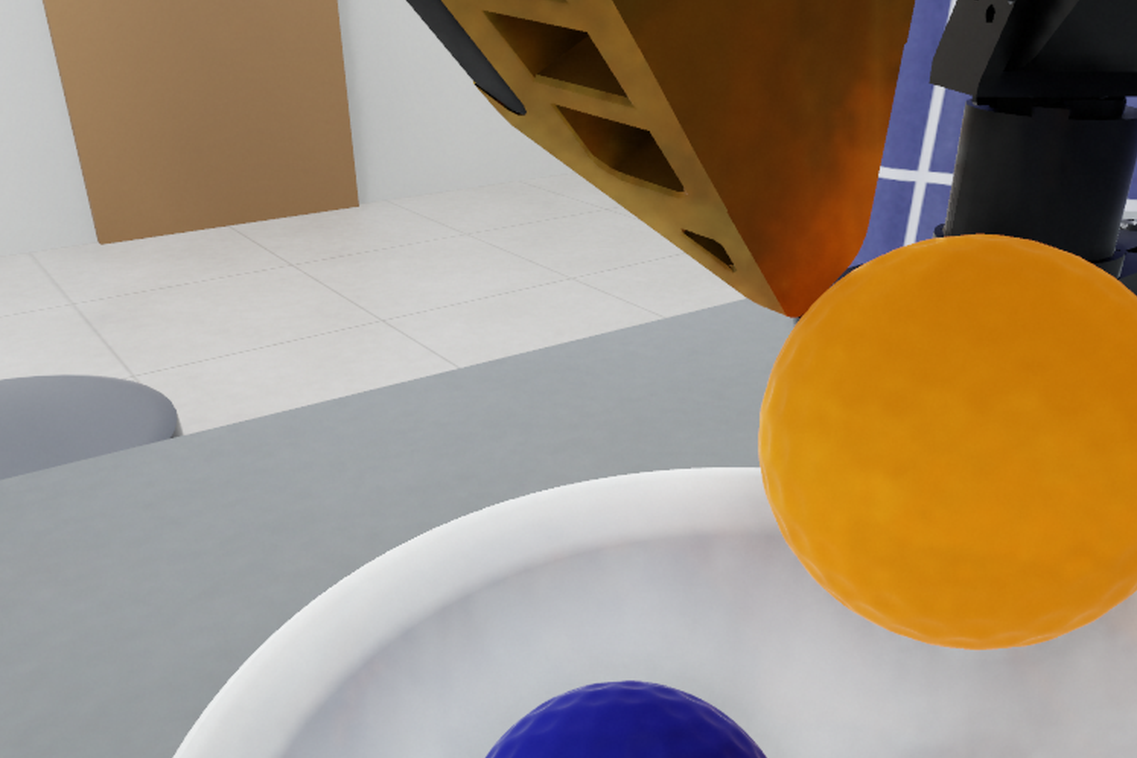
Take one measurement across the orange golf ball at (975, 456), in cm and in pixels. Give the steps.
Physical size ≈ 3.5 cm
Edges: (914, 639), (1046, 245)
Size in pixels = √((1046 - 914)² + (639 - 245)²) = 416 px
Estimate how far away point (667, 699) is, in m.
0.104
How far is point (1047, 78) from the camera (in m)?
0.327
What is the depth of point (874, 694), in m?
0.133
